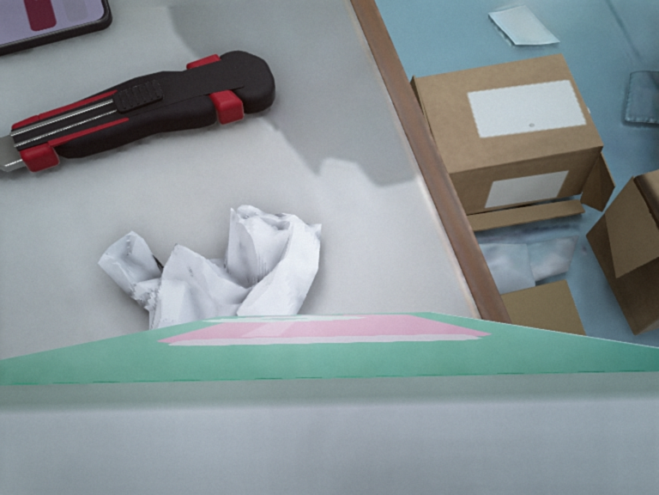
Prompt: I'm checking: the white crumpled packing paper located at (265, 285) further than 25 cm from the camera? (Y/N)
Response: Y.

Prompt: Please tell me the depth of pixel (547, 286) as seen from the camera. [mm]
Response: Approx. 1070 mm.

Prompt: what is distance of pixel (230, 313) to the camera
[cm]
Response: Approx. 38.1 cm.

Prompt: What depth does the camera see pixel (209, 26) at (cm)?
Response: Approx. 47.0 cm.

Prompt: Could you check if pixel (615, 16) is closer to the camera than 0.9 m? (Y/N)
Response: N.

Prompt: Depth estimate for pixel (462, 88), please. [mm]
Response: Approx. 1189 mm.

